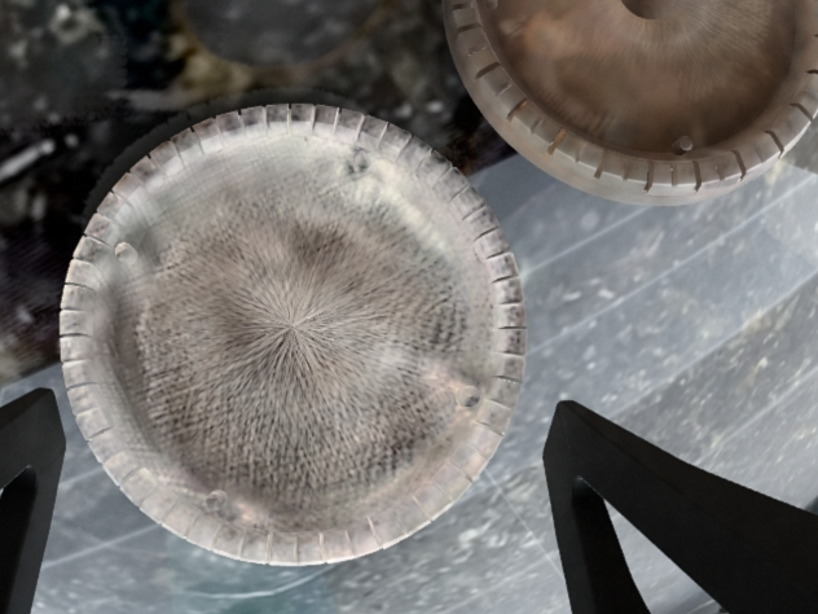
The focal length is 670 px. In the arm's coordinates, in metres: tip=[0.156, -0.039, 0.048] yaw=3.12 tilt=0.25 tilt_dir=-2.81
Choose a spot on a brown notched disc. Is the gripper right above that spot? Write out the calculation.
Brown notched disc: pixel (671, 17)
Spot straight below the gripper: (297, 410)
Gap right in the picture ~ 0.070 m
Gap up in the picture ~ 0.074 m
Picture right, in the arm's axes = (cos(yaw), sin(yaw)) = (cos(3.12), sin(3.12)) = (-1.000, 0.022)
Picture up, in the arm's axes = (-sin(yaw), cos(yaw)) = (-0.022, -1.000)
Move = gap right * picture right + gap up * picture up = 0.070 * (-1.000, 0.022) + 0.074 * (-0.022, -1.000) = (-0.072, -0.072) m
Goal = tip + move = (0.156, -0.039) + (-0.072, -0.072) = (0.084, -0.111) m
Distance to move = sqrt((-0.072)**2 + (-0.072)**2) = 0.102 m
Lined up (within 0.02 m)? 0.102 >= 0.02, so no
